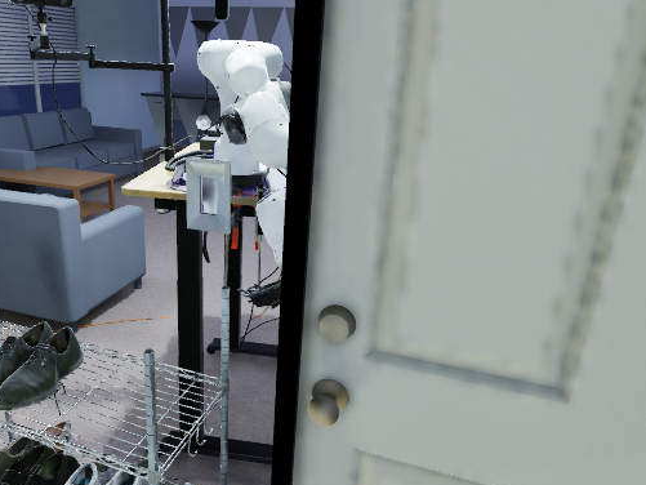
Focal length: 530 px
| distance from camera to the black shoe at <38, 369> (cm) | 133.9 |
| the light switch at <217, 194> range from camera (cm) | 86.8 |
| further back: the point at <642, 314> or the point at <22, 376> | point at <22, 376> |
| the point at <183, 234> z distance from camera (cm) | 167.6 |
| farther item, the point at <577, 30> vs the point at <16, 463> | point at <16, 463> |
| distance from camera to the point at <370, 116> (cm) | 75.1 |
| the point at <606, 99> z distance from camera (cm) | 68.0 |
